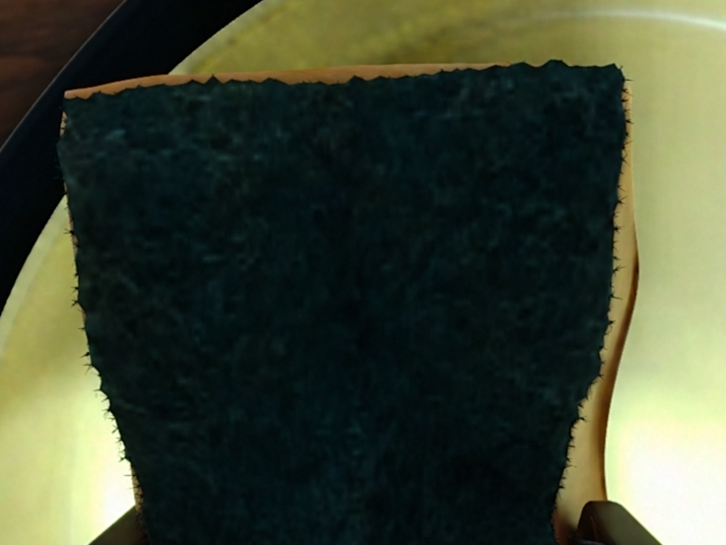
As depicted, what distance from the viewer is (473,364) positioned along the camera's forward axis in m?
0.080

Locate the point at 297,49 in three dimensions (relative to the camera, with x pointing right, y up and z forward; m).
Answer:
(-0.009, 0.032, 0.135)

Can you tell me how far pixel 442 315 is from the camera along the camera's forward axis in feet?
0.261

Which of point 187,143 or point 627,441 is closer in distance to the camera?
point 187,143

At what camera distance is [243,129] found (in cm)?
7.9

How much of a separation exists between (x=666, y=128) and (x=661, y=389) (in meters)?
0.040

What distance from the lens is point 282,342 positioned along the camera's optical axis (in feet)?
0.258

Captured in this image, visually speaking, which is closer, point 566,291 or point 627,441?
point 566,291

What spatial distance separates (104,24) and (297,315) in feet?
0.226

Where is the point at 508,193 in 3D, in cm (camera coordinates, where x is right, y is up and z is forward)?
(1.2, 0.7, 7.9)

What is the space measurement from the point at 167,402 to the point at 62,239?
0.193ft

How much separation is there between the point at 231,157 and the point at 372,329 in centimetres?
1.9

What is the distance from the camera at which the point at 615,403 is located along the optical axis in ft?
0.477

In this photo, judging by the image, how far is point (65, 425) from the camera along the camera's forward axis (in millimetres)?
144

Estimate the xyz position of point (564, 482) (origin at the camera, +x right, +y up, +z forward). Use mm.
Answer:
(20, -20, 90)

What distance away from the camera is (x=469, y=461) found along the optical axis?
8.0 centimetres

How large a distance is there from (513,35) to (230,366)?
8.5 centimetres

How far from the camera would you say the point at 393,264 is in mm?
80

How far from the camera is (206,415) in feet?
0.253
